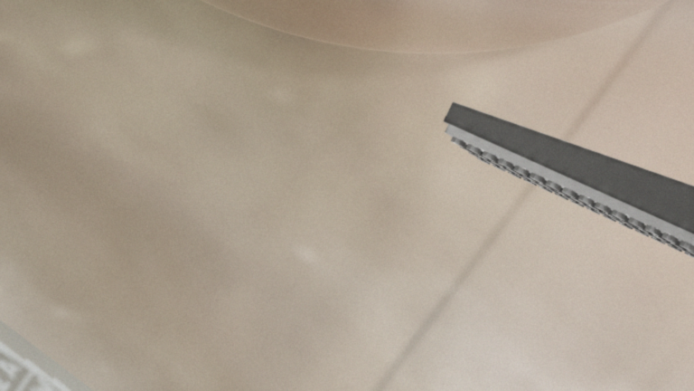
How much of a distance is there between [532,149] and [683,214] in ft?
0.119

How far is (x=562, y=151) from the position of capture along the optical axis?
1.751ft

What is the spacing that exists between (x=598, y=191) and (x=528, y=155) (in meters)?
0.018

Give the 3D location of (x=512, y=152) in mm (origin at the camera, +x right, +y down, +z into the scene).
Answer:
(34, -9, 540)

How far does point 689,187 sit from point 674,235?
0.033 ft

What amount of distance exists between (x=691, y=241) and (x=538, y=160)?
1.50 inches

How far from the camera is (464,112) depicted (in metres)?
0.546

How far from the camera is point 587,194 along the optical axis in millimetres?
530

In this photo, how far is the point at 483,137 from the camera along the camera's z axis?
54.3 cm

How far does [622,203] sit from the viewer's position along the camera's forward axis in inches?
20.72

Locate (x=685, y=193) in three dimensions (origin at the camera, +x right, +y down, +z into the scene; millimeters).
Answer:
(68, 0, 520)

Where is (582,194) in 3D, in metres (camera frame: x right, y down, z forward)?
(0.048, 0.000, 0.530)

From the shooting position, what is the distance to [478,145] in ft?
1.783

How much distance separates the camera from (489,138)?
1.778 feet

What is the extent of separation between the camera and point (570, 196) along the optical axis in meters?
0.539

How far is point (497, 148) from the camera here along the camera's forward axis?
54.1 cm
